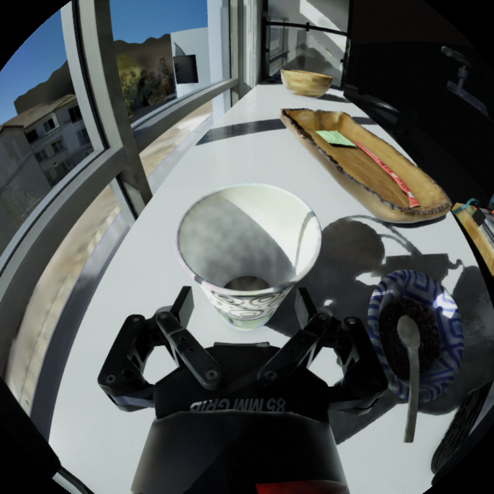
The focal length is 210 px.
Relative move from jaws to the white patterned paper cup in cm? 0.3 centimeters to the right, 2.4 centimeters up, 3.0 centimeters forward
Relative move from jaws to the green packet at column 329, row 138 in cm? 19.7 centimeters to the right, 19.1 centimeters up, 32.5 centimeters forward
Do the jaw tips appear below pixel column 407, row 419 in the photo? no
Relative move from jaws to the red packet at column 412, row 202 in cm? 30.5 centimeters to the right, 7.3 centimeters up, 14.7 centimeters forward
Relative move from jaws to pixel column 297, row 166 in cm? 10.3 centimeters to the right, 11.4 centimeters up, 26.4 centimeters forward
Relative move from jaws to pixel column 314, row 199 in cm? 11.2 centimeters to the right, 5.9 centimeters up, 17.4 centimeters forward
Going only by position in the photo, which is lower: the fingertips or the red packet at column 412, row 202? the fingertips
